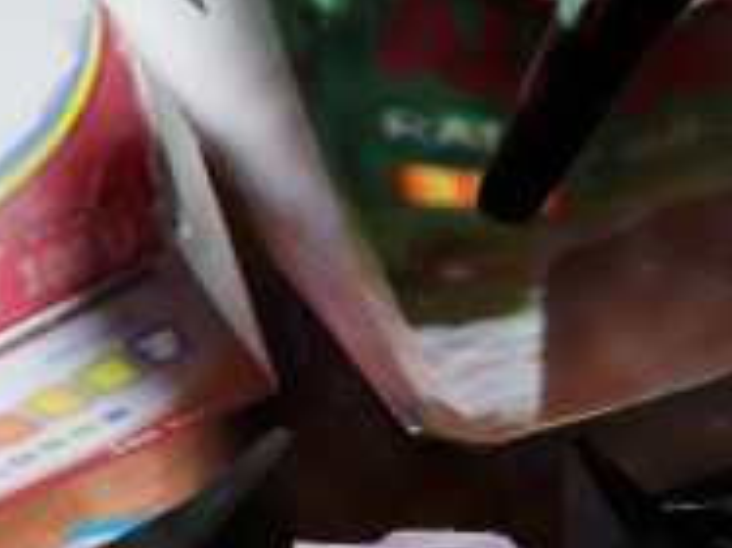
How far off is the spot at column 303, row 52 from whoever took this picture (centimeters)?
7.3 cm
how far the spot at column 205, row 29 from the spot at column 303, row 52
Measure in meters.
0.012 m
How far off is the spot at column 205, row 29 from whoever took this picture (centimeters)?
8.1 cm
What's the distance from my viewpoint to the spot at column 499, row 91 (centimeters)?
7.0 cm
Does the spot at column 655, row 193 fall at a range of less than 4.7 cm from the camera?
No
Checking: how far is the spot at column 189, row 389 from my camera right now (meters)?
0.178 m
